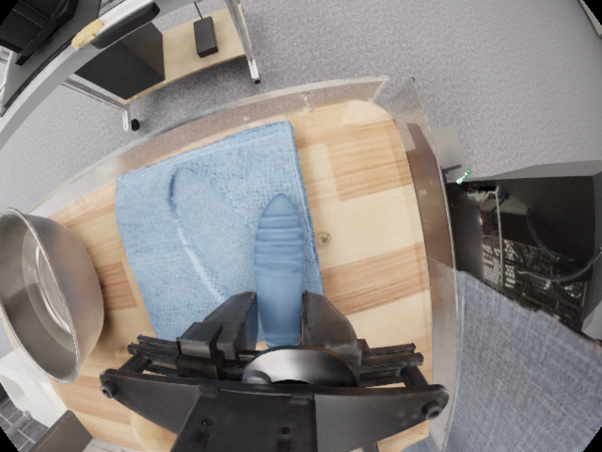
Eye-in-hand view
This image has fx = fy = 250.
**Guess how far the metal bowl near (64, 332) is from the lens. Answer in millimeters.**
125 mm

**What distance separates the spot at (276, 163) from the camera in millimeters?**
111 mm

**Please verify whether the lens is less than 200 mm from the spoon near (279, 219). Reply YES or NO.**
YES

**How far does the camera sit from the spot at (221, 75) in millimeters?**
671 mm

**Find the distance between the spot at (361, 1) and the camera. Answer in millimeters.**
636 mm

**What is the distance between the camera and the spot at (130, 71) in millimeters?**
463 mm

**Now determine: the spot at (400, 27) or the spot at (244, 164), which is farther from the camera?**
The spot at (400, 27)

